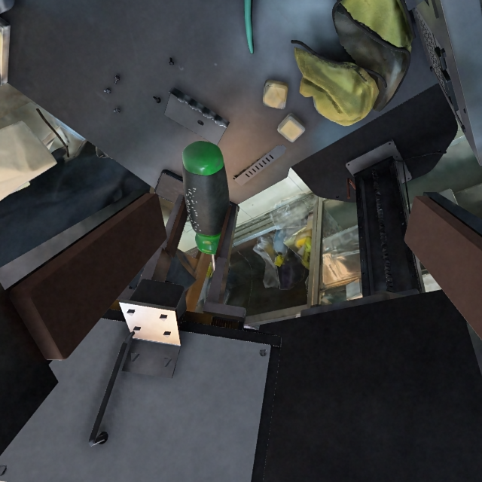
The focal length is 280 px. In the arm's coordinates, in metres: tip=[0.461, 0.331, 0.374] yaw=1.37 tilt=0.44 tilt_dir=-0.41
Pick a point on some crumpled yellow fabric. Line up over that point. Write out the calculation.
Crumpled yellow fabric: pixel (349, 84)
Spot straight below the gripper: above the image
Offset right in the image ≈ 0.045 m
Offset up in the image ≈ -0.088 m
Image right, in the arm's axes = (cos(yaw), sin(yaw)) = (cos(1.37), sin(1.37)) = (0.199, 0.980)
Image up, in the arm's axes = (-sin(yaw), cos(yaw)) = (-0.980, 0.199)
Move = offset right · image right + offset up · image up = 0.045 · (0.199, 0.980) + (-0.088) · (-0.980, 0.199) = (0.095, 0.027) m
Goal = tip + move = (0.461, 0.331) + (0.095, 0.027) = (0.556, 0.358) m
Length of the move = √(0.095² + 0.027²) = 0.099 m
Already lined up (within 0.02 m)? 0.099 ≥ 0.02, so no
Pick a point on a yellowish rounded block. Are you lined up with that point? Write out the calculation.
Yellowish rounded block: pixel (273, 91)
Spot straight below the gripper: above the image
Offset right in the image ≈ -0.053 m
Offset up in the image ≈ -0.118 m
Image right, in the arm's axes = (cos(yaw), sin(yaw)) = (cos(1.37), sin(1.37)) = (0.199, 0.980)
Image up, in the arm's axes = (-sin(yaw), cos(yaw)) = (-0.980, 0.199)
Move = offset right · image right + offset up · image up = -0.053 · (0.199, 0.980) + (-0.118) · (-0.980, 0.199) = (0.105, -0.075) m
Goal = tip + move = (0.461, 0.331) + (0.105, -0.075) = (0.566, 0.256) m
Length of the move = √(0.105² + (-0.075)²) = 0.129 m
Lined up (within 0.02 m)? 0.129 ≥ 0.02, so no
